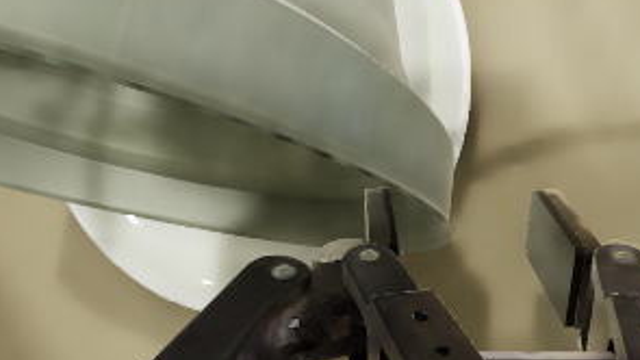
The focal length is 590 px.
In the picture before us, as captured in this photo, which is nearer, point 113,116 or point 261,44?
point 261,44

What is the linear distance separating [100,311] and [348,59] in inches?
10.64

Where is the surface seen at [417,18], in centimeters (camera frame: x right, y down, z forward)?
(4.0, -6.5, 23.5)

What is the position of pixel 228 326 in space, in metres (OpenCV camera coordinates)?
(-0.016, 0.026, 0.104)

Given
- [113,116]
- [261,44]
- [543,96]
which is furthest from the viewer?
[113,116]

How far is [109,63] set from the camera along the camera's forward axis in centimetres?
7.9

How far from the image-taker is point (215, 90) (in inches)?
3.36

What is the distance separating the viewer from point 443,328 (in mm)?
95

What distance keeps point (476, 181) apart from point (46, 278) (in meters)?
0.24

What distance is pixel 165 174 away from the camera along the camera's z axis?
283 millimetres

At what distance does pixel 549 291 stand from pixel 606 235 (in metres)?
0.10

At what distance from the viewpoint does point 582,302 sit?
0.14 metres

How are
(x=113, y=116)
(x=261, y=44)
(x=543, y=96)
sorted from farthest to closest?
1. (x=113, y=116)
2. (x=543, y=96)
3. (x=261, y=44)

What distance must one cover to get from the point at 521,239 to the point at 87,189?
19.5 centimetres

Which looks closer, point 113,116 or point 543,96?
point 543,96

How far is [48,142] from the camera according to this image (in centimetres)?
26.7

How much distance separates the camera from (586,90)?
0.759ft

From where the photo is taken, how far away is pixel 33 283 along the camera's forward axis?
1.108 ft

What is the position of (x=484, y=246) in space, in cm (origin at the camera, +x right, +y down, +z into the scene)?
(7.2, 2.9, 25.1)

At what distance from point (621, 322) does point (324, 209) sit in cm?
16.6

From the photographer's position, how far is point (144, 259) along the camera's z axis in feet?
0.93

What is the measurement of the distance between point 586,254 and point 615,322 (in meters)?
0.04
